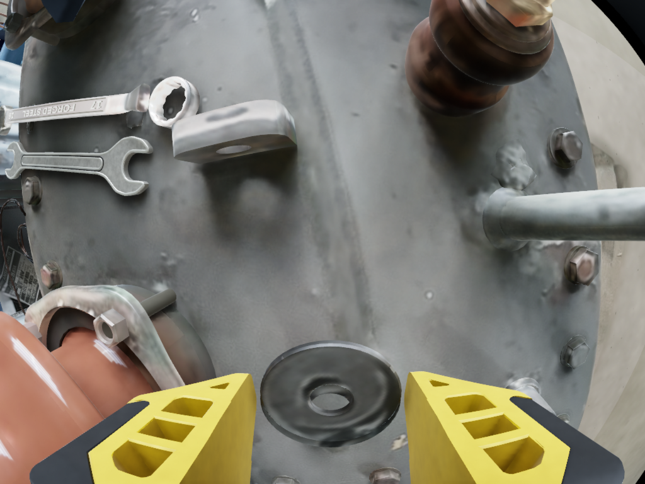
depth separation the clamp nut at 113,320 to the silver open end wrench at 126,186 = 43 mm
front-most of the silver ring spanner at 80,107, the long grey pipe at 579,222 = The long grey pipe
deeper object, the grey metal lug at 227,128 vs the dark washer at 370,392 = The grey metal lug
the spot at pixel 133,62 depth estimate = 146 mm
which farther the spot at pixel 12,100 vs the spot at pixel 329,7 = The spot at pixel 12,100
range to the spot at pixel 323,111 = 142 mm
